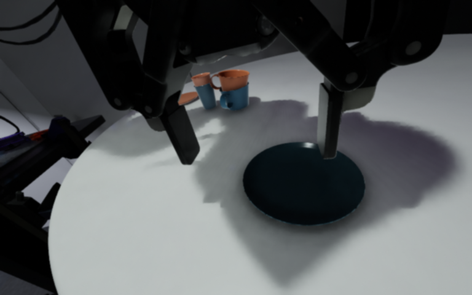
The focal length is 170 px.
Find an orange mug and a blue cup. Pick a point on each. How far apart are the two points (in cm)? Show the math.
Orange mug: pixel (231, 76), depth ≈ 34.2 cm
Blue cup: pixel (206, 93), depth ≈ 35.4 cm
Offset across the image ≈ 6.1 cm
Depth offset = 35.4 - 34.2 = 1.2 cm
Straight-line distance = √(offset across the image² + depth offset²) = √(6.1² + 1.2²) = 6.2 cm
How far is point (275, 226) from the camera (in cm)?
12.6
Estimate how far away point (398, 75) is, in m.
0.295
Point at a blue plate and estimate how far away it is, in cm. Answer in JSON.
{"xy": [329, 185], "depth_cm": 14.2}
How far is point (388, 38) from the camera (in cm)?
6.2
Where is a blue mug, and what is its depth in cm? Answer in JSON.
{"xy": [230, 97], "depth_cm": 31.6}
